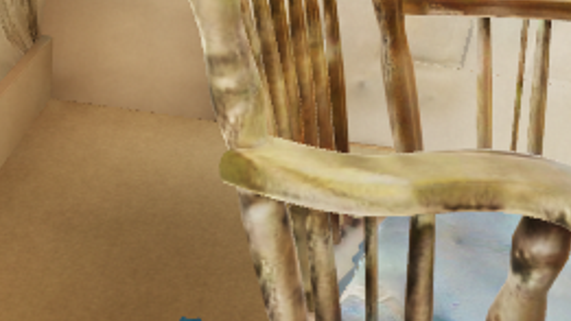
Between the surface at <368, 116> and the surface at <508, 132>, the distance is 33.6 centimetres.
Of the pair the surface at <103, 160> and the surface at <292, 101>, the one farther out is the surface at <103, 160>.
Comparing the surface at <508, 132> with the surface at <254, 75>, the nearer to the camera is the surface at <254, 75>.
